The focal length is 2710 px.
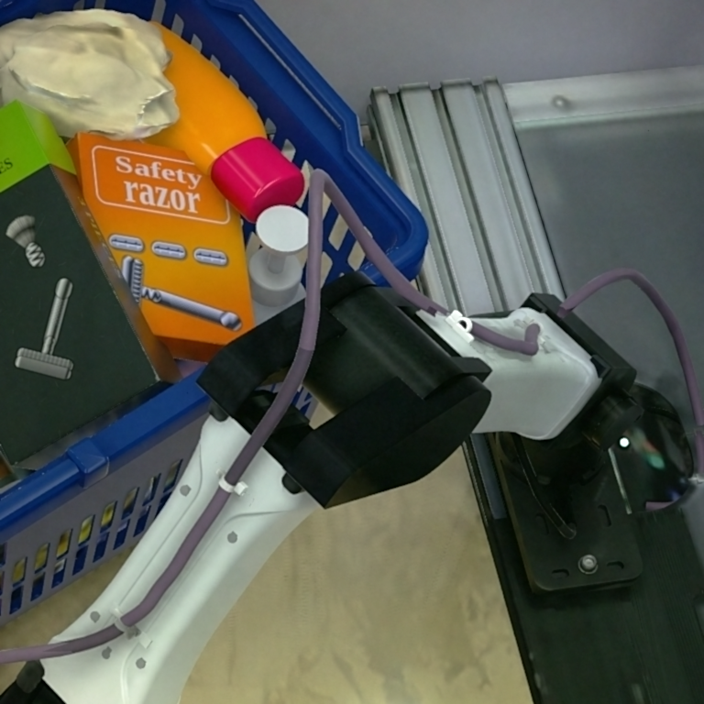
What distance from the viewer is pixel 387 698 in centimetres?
160.5

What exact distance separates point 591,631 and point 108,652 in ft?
1.34

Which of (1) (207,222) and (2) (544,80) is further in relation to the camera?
(2) (544,80)

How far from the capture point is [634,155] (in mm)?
1841

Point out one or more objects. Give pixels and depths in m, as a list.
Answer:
- orange box (164, 269): 1.525 m

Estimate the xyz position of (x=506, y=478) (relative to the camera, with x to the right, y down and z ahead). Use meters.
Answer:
(0.095, 0.078, 1.667)

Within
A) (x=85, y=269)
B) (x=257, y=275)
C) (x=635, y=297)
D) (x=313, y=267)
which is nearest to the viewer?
(x=313, y=267)

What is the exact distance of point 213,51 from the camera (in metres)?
1.61

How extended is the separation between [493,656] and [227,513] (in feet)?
1.25

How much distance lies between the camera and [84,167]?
1.53 metres

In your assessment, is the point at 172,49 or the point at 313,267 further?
the point at 172,49

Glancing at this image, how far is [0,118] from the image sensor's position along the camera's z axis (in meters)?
1.50

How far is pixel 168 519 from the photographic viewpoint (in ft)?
4.31

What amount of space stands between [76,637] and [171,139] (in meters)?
0.35

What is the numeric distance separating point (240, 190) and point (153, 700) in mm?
338

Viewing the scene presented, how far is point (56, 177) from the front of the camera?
1487 millimetres

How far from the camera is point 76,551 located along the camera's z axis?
61.71 inches

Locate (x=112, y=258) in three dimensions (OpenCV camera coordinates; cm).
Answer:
(-13.3, -5.2, 150.5)
